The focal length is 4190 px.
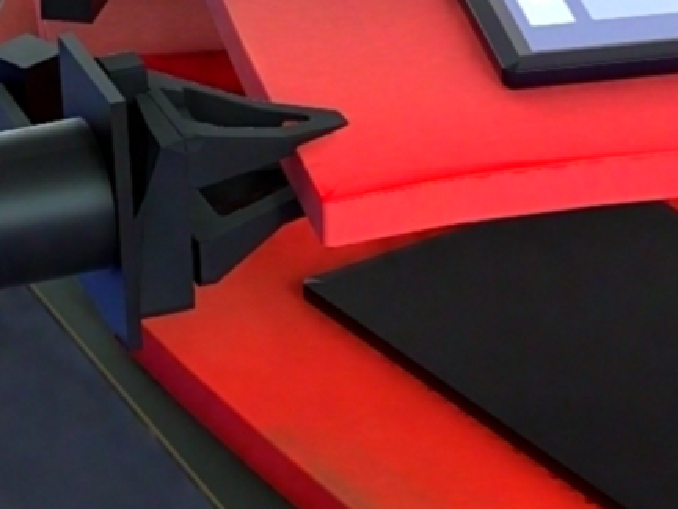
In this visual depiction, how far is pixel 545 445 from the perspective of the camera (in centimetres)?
157.8

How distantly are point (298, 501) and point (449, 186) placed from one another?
144 millimetres

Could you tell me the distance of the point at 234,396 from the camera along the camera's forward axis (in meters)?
1.63

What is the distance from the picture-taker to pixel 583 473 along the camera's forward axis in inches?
61.37

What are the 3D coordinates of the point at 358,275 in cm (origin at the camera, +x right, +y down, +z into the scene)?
(0.8, 0.9, 170.0)

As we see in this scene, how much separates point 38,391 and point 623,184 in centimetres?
178.4

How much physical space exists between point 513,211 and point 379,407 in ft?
0.39

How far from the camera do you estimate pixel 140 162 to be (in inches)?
61.84

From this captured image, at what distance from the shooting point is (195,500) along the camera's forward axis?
10.333 ft

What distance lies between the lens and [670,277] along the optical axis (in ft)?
5.56

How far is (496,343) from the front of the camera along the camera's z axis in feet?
5.41

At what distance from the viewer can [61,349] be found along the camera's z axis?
11.019 ft

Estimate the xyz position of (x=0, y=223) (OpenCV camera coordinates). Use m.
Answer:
(-0.122, -0.011, 1.516)

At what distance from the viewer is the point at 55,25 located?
1872 millimetres

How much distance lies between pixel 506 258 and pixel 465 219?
16.9 centimetres

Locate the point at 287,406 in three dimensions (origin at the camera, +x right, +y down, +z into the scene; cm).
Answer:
(-2.0, 5.9, 162.6)
